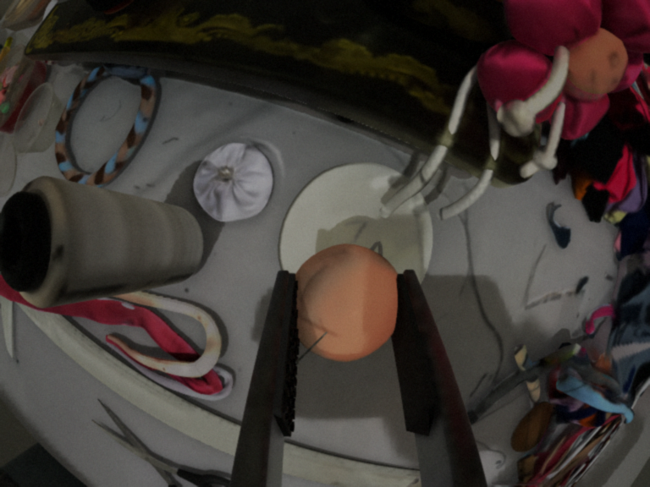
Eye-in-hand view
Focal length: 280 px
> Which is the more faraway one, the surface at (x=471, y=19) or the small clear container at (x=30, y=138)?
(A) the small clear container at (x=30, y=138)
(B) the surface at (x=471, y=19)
A
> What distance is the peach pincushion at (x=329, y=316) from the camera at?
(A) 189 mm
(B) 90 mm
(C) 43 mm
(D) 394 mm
B
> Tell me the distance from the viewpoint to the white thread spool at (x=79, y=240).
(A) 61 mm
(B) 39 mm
A
